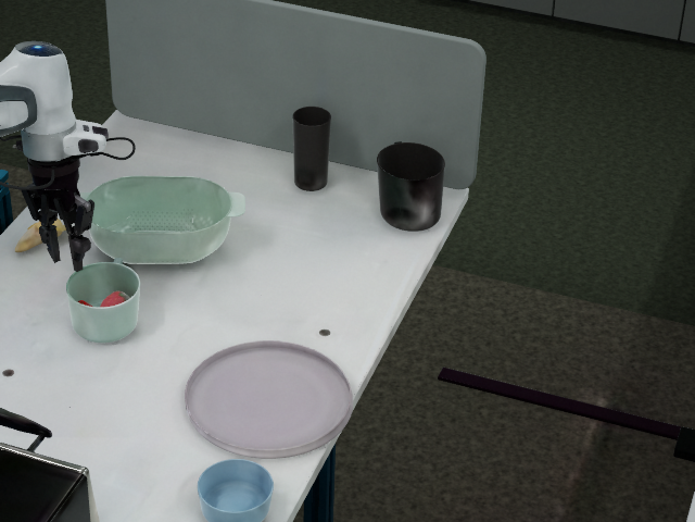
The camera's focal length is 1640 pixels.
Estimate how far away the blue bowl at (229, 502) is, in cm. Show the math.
Actual span ≈ 11.2 cm
Edge pixels: (197, 490), (273, 490)
Apparent span = 273 − 197 = 76 px
Depth = focal length × actual span ÷ apparent span = 1640 × 11.2 ÷ 76 = 241.7 cm
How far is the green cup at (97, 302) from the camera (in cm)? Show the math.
Actual span ≈ 11.7 cm
Edge pixels: (69, 307), (139, 295)
Apparent span = √((139 − 69)² + (307 − 295)²) = 71 px
Depth = focal length × actual span ÷ apparent span = 1640 × 11.7 ÷ 71 = 270.3 cm
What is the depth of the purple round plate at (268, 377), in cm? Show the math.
Actual span ≈ 27.1 cm
Edge pixels: (184, 399), (352, 399)
Apparent span = 352 − 184 = 168 px
Depth = focal length × actual span ÷ apparent span = 1640 × 27.1 ÷ 168 = 264.5 cm
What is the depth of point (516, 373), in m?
3.853
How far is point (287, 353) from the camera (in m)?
2.741
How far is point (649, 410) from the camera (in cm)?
376.2
